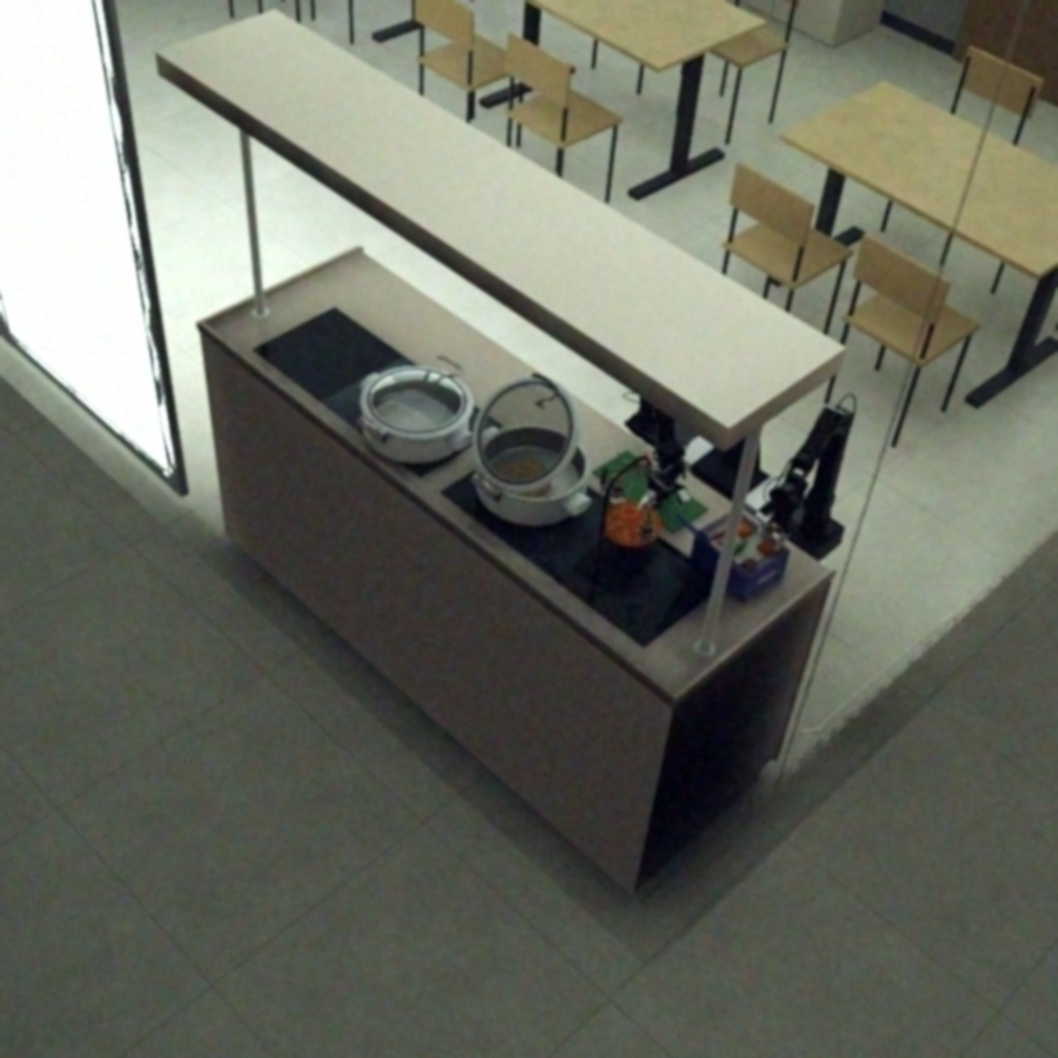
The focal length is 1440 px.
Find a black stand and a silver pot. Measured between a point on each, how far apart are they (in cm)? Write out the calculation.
Black stand: at (619, 564), depth ≈ 400.9 cm
Silver pot: at (418, 400), depth ≈ 424.7 cm
Difference in the image plane ≈ 75.0 cm
Depth difference = 424.7 − 400.9 = 23.8 cm
Distance = √(difference in the image plane² + depth difference²) = √(75.0² + 23.8²) = 78.7 cm
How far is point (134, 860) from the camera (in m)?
4.35
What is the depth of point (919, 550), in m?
5.48
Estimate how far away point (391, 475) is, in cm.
418.2
